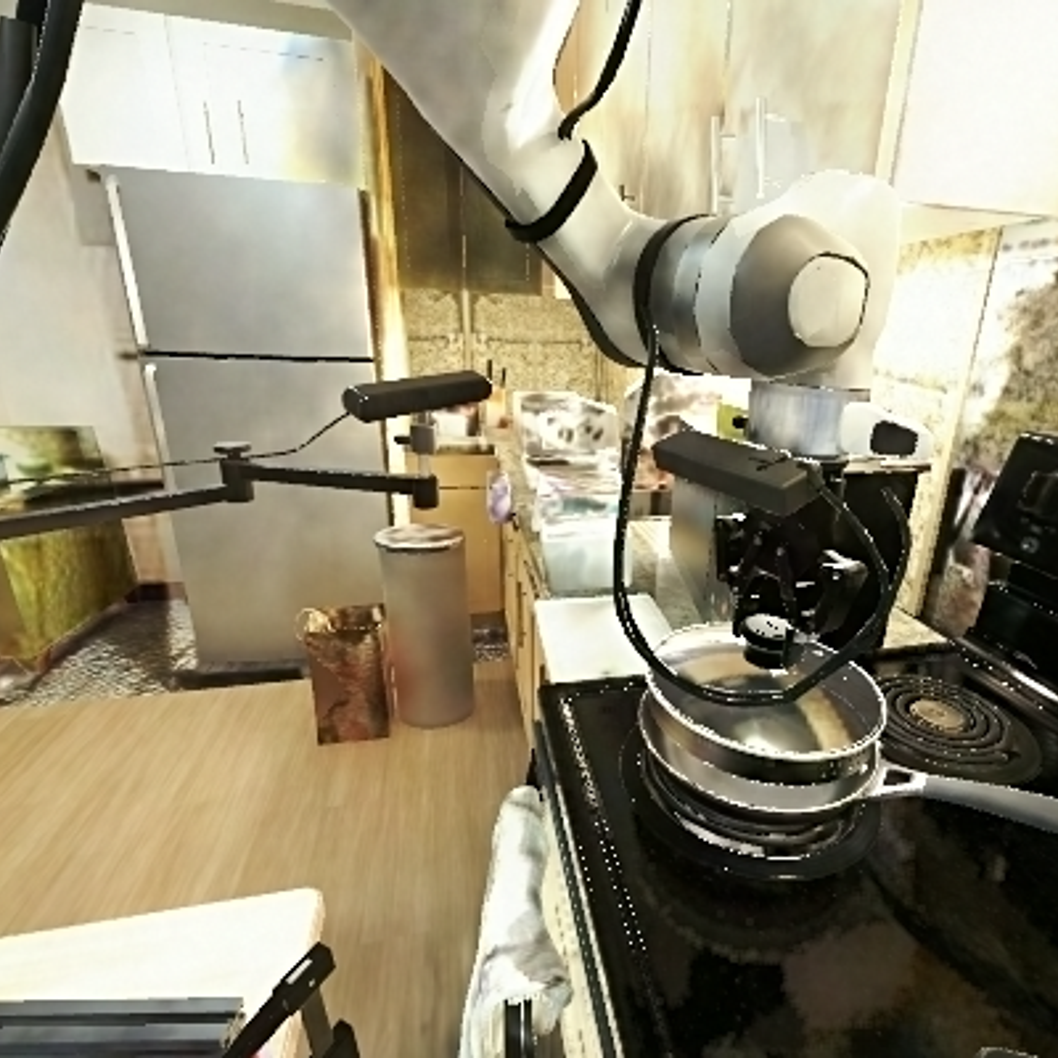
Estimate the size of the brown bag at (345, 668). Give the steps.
Physical span ≈ 43.8 cm
Edges: (338, 605), (353, 740)
Span in pixels = √((353 − 338)² + (740 − 605)²) = 136 px
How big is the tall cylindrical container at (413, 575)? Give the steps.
Physical span ≈ 69.9 cm
Edges: (418, 524), (431, 729)
Span in pixels = √((431 − 418)² + (729 − 524)²) = 205 px
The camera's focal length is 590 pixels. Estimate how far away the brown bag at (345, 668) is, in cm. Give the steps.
Distance = focal length × physical span / span in pixels = 590 × 43.8 / 136 = 190.0 cm
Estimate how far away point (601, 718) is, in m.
0.628
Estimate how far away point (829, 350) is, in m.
0.353
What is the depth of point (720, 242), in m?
0.332
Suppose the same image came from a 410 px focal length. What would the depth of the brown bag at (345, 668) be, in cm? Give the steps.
Distance = focal length × physical span / span in pixels = 410 × 43.8 / 136 = 132.0 cm
